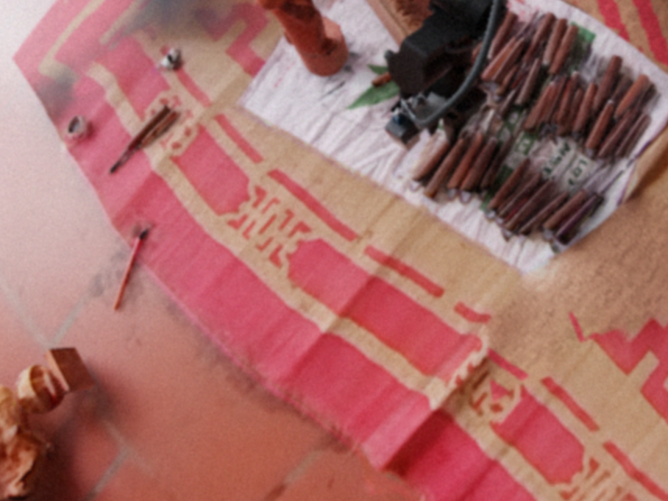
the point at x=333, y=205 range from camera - 87.2 cm
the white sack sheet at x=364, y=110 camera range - 87.1 cm
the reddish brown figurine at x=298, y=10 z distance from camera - 69.2 cm
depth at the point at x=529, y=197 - 79.5 cm
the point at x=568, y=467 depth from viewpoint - 74.6 cm
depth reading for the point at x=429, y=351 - 81.2 cm
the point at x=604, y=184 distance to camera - 78.6 cm
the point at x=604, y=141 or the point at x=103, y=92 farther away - the point at x=103, y=92
